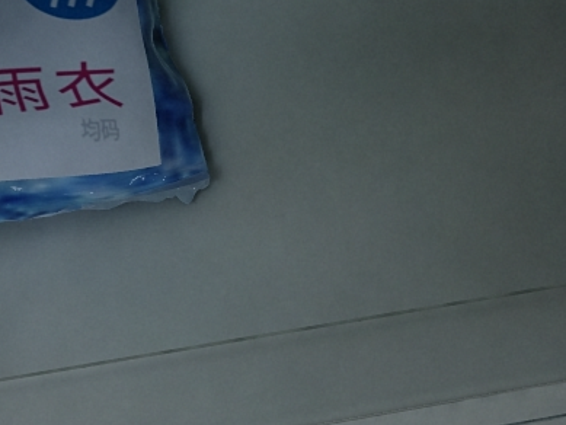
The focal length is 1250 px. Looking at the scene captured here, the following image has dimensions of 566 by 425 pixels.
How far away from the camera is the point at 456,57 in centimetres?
35.2

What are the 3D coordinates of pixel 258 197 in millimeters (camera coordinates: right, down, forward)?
(-6, -4, 328)

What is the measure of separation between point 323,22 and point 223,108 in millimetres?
41

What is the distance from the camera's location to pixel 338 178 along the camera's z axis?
1.089 feet

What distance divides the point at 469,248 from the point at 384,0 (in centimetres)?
8.0

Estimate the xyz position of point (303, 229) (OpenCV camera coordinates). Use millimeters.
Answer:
(5, 4, 325)

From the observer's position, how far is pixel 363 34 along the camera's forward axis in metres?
0.35

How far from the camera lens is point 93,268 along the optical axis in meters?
0.32

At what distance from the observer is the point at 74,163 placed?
310 mm

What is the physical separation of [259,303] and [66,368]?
5.0cm

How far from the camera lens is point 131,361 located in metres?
0.31

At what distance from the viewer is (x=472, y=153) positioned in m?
0.34

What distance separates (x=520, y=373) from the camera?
31.3 cm

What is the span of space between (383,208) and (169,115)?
0.200 feet

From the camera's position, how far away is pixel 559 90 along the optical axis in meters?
0.35

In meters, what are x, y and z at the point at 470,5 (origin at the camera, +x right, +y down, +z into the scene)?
(0.054, -0.060, 0.361)

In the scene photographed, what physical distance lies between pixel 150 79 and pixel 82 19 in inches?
0.94
